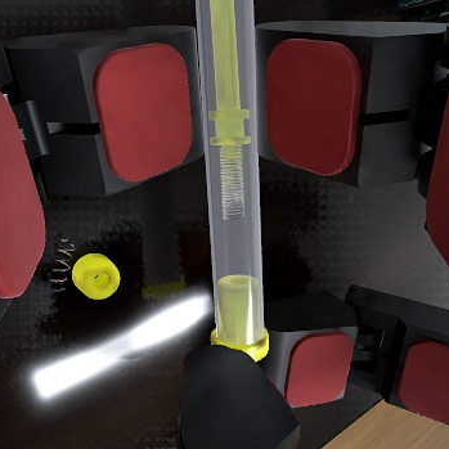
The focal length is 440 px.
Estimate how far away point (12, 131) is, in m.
0.081
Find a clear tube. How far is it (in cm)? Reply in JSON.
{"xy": [238, 152], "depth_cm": 14.3}
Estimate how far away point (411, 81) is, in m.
0.107
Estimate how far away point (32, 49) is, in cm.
10.2
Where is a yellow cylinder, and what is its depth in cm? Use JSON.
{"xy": [84, 272], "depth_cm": 15.7}
